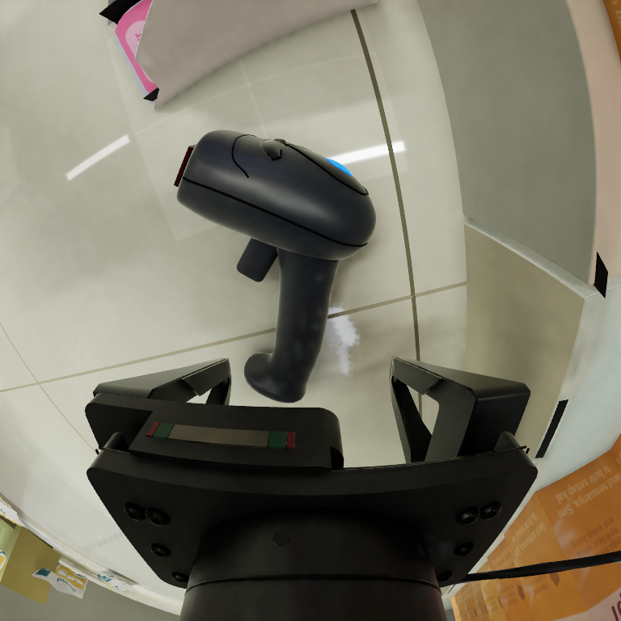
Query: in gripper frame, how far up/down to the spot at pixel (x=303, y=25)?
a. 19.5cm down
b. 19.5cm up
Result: b.
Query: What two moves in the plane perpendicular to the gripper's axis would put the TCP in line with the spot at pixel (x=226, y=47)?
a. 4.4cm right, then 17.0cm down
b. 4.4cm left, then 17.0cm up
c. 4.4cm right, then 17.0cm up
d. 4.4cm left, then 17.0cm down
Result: b.
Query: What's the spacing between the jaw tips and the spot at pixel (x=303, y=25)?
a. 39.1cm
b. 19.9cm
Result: b.
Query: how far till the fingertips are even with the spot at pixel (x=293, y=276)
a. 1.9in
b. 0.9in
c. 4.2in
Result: b.
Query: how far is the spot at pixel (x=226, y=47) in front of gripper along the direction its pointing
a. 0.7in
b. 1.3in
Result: a.
